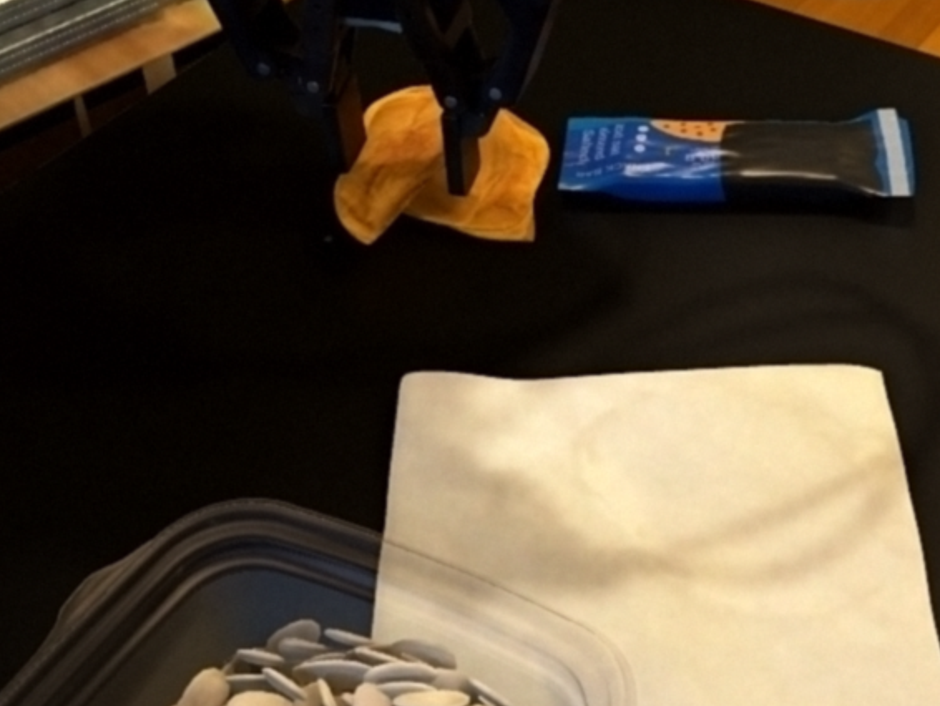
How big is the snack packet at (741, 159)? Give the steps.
Actual span ≈ 13.8 cm
Opposite edges: (561, 165), (911, 155)
Span in the image = √((911 − 561)² + (165 − 155)²) = 350 px
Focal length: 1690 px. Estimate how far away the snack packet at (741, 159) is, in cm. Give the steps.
Depth = focal length × actual span / span in the image = 1690 × 13.8 / 350 = 66.6 cm
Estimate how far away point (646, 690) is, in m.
0.479
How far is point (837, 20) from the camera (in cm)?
215.3
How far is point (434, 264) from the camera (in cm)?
63.8
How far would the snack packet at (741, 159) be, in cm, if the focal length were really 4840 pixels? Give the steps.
Depth = focal length × actual span / span in the image = 4840 × 13.8 / 350 = 190.8 cm
